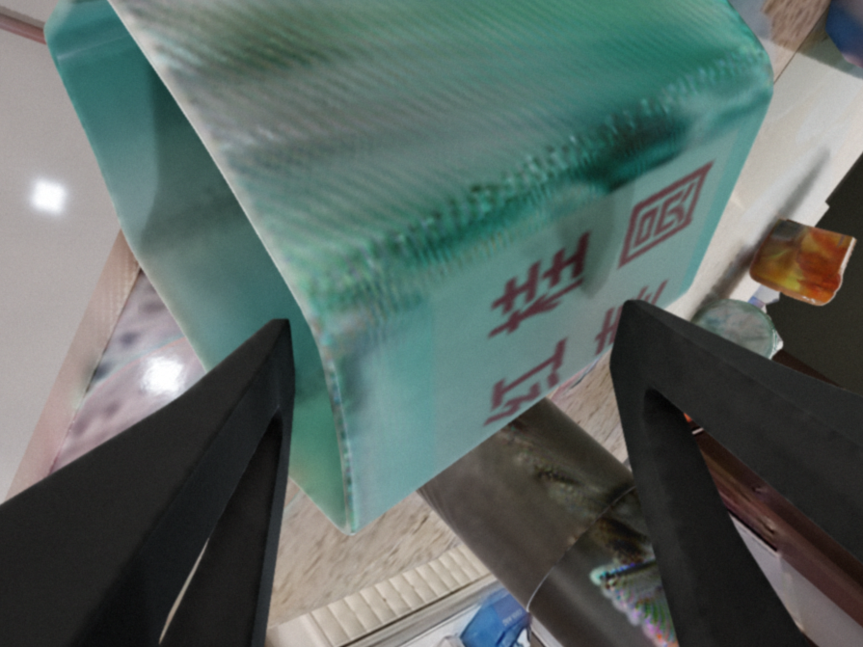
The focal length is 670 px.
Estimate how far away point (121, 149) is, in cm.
14.8
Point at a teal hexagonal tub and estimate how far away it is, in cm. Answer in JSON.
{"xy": [545, 58], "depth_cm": 9.5}
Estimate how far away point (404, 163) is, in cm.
8.2
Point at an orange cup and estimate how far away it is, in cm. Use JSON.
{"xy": [788, 253], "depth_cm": 54.6}
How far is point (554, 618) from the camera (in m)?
0.267
